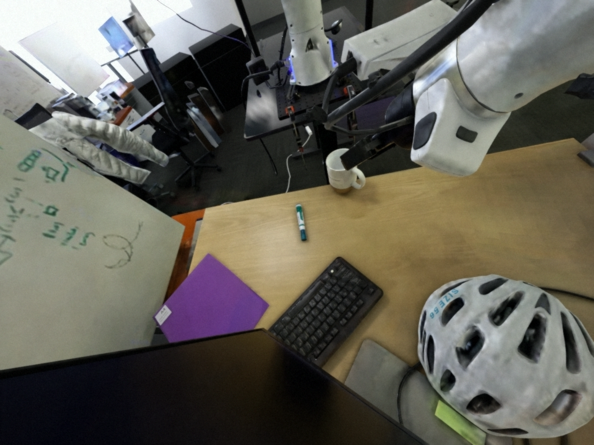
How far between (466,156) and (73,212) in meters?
0.851

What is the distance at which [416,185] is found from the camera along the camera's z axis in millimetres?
561

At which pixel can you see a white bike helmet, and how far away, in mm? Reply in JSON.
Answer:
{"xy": [476, 326], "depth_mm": 288}

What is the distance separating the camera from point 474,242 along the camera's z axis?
0.449 metres

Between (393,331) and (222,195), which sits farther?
(222,195)

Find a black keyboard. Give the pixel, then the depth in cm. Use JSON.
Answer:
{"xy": [319, 315], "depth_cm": 43.6}

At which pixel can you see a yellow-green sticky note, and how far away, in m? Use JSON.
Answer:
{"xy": [477, 438], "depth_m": 0.302}

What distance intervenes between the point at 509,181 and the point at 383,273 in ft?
1.396

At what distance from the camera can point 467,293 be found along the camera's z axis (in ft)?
1.065

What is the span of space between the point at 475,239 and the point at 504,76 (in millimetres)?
448

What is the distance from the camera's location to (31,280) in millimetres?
424

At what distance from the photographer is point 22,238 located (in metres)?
0.422

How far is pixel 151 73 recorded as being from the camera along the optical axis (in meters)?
1.484

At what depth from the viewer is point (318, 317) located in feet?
1.428

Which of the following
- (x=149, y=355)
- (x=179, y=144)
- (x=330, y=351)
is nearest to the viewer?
(x=149, y=355)

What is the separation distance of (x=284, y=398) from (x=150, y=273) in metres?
0.748

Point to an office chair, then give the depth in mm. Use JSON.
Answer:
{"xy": [173, 141], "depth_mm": 1742}

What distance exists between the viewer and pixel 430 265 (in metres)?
0.449

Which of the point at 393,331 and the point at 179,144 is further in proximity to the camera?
the point at 179,144

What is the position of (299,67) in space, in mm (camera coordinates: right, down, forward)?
(9, -546, 655)

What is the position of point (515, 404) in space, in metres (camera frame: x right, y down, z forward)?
(0.292, 0.244, 0.248)

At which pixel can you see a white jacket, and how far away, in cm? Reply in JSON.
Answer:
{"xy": [58, 130], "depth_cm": 99.0}
